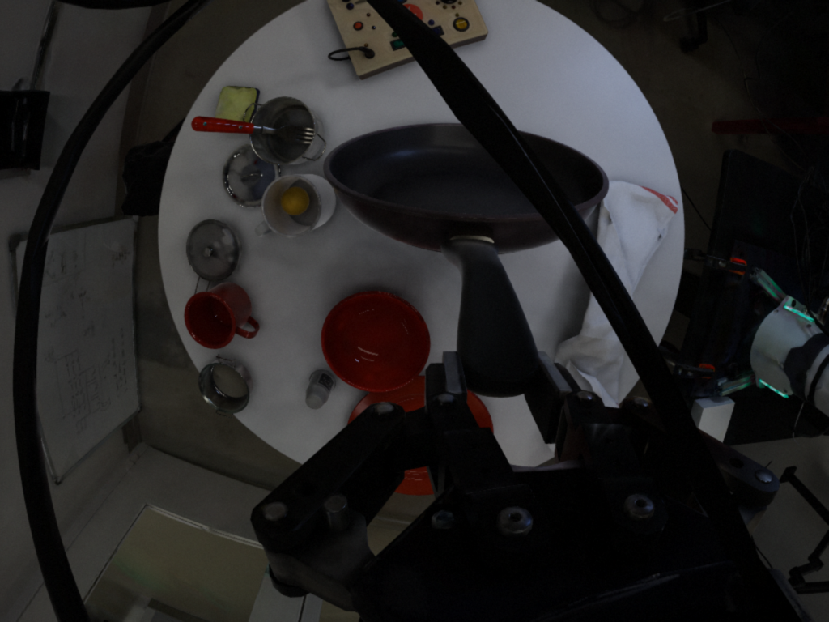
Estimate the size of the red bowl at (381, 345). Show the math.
True size ≈ 16.2 cm
Edge pixels: (321, 341), (430, 341)
Size in pixels = 430 - 321 = 109 px
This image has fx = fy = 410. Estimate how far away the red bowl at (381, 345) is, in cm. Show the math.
Depth = focal length · true size / size in pixels = 410 · 16.2 / 109 = 60.9 cm
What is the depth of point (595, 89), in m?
0.53
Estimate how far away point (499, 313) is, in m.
0.17
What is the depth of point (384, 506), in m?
1.73
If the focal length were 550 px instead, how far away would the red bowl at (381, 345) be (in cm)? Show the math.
Depth = focal length · true size / size in pixels = 550 · 16.2 / 109 = 81.7 cm
